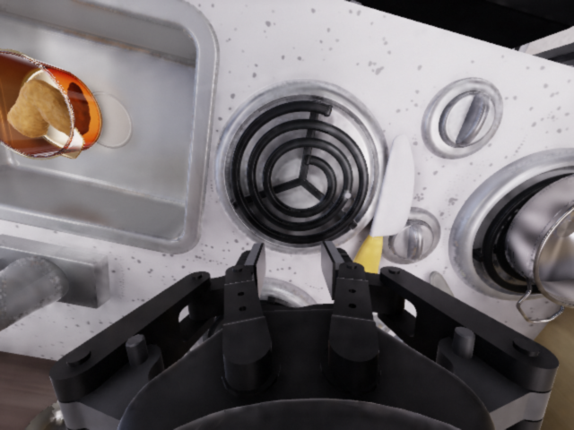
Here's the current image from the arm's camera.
Prompt: How far are the dial at (x=472, y=120) and the silver pot at (x=542, y=256) from each other?
Response: ~12.5 cm

Prompt: How much distance separates the camera from the white yellow utensil at (x=391, y=202)?
Response: ~17.0 cm

Prompt: How far into the scene is the silver pot at (x=542, y=256), counting from the camera?
Response: ~17.6 cm

Prompt: Tell me the distance from the viewpoint to the spot at pixel (x=49, y=260).
Response: ~19.6 cm

Prompt: I'm wondering how far the spot at pixel (x=165, y=203) is from the white yellow utensil at (x=391, y=202).
Response: ~23.0 cm

Prompt: need distance the spot at pixel (x=239, y=301) to the spot at pixel (x=573, y=193)
Response: ~20.9 cm

